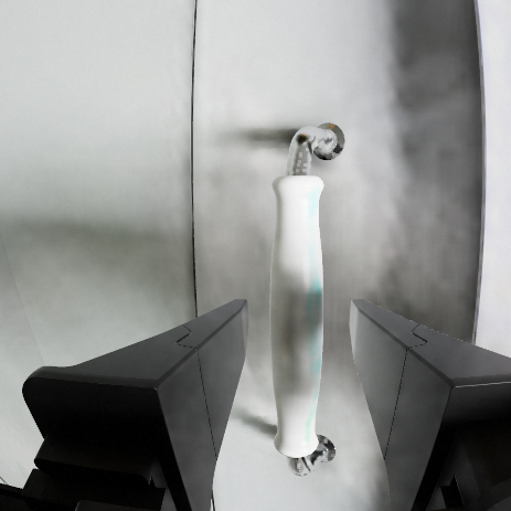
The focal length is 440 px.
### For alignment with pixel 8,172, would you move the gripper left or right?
Left.

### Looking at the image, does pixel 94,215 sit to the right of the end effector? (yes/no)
No.

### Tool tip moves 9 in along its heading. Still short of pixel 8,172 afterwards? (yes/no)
No.

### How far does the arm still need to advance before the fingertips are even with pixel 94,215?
About 10.4 cm.

